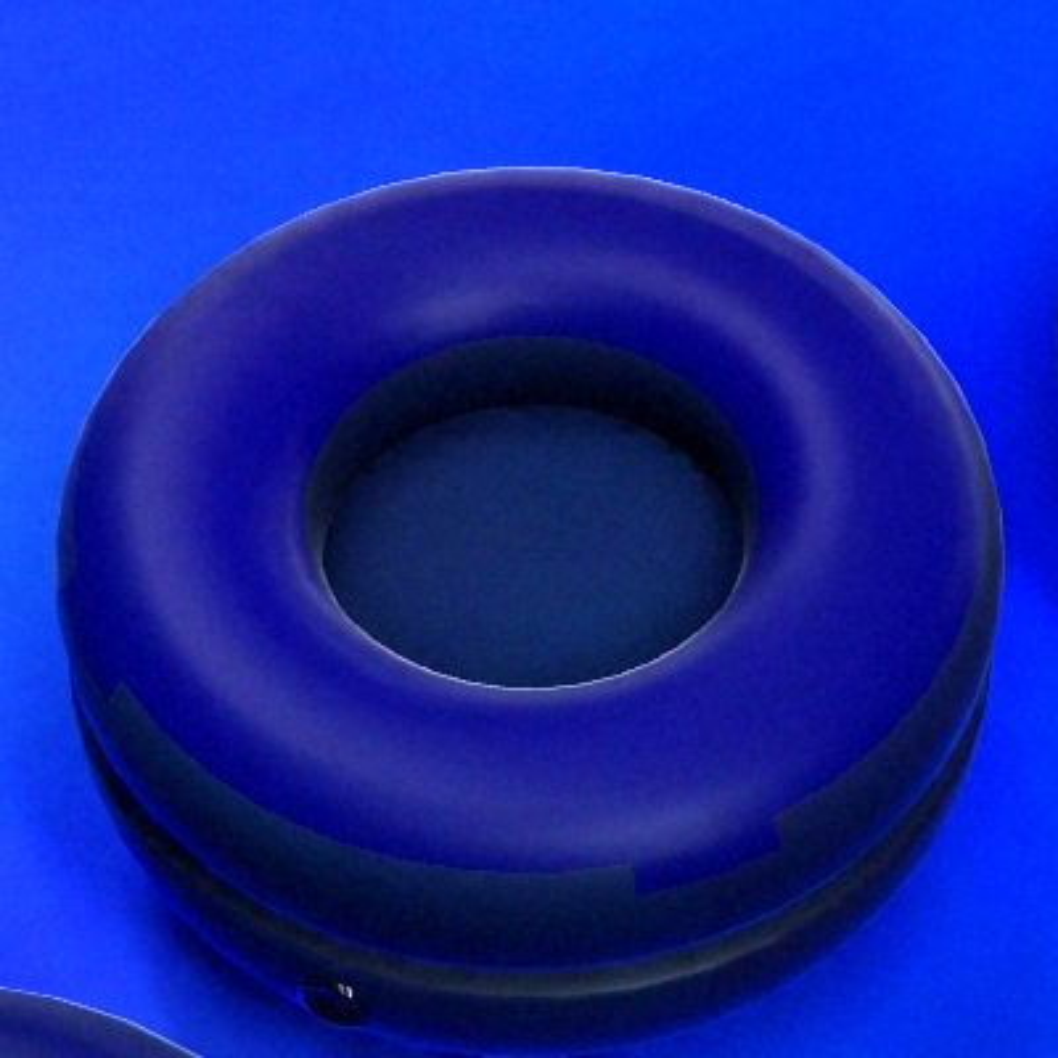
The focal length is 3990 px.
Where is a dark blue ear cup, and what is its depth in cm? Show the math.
Position in the image: (551, 495)
Edge pixels: (56, 612), (999, 612)
Span in the image = 999 - 56 = 943 px
True span ≈ 7.8 cm
Depth = focal length × true span / span in the image = 3990 × 7.8 / 943 = 33.0 cm
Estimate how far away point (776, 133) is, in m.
0.424
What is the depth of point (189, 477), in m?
0.333
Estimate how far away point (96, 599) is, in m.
0.328
